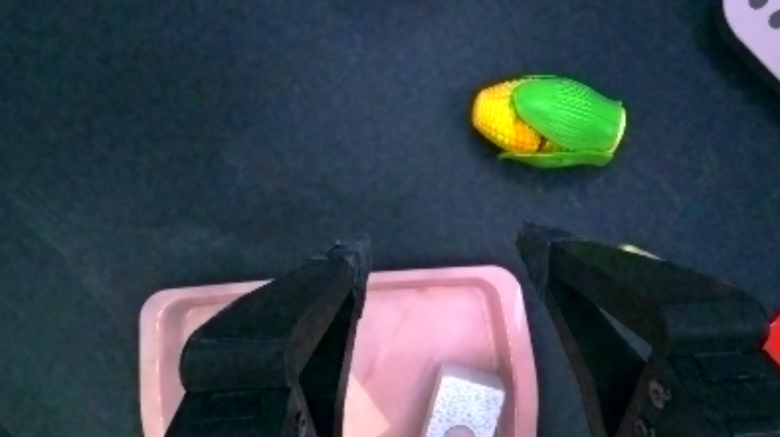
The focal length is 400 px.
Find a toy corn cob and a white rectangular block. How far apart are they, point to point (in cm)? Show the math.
Toy corn cob: at (594, 121), depth ≈ 19.7 cm
White rectangular block: at (458, 394), depth ≈ 22.1 cm
Difference in the image plane ≈ 15.7 cm
Depth difference = 22.1 - 19.7 = 2.4 cm
Distance = sqrt(difference in the image plane^2 + depth difference^2) = sqrt(15.7^2 + 2.4^2) = 15.9 cm
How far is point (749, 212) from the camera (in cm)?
24.4
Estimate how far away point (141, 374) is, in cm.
23.1
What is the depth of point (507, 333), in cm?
23.2
